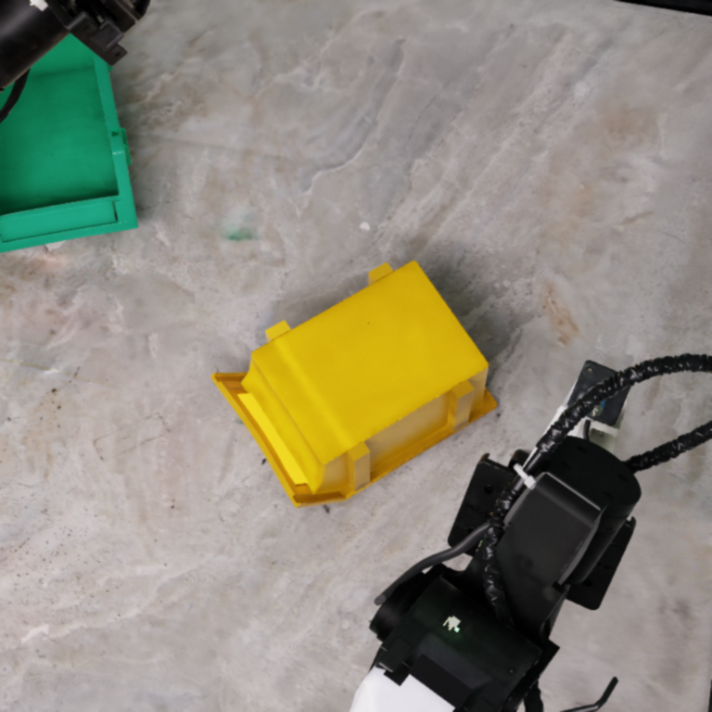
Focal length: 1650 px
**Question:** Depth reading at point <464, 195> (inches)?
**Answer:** 52.2

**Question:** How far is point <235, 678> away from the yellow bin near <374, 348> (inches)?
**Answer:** 10.1

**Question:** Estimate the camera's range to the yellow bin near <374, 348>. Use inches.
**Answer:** 46.9

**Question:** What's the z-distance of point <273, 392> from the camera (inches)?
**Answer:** 46.7

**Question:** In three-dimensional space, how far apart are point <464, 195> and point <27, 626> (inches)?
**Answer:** 18.9

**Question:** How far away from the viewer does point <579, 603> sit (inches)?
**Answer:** 39.4

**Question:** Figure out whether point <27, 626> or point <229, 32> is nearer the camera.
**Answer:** point <27, 626>

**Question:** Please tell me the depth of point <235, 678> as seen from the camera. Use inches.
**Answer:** 46.5

